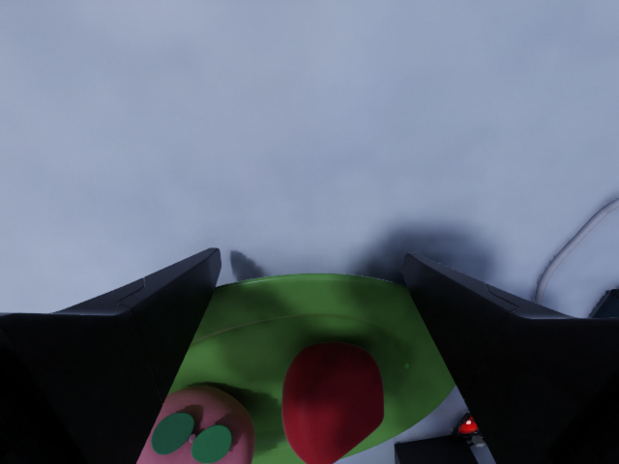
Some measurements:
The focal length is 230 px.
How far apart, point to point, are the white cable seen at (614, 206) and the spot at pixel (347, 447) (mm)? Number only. 169
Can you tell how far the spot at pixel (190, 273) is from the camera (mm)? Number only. 80
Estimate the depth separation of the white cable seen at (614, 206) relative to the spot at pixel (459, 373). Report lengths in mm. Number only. 35
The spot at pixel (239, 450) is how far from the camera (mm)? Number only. 120
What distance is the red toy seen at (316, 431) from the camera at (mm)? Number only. 100
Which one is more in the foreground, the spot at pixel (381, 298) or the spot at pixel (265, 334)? spot at pixel (381, 298)
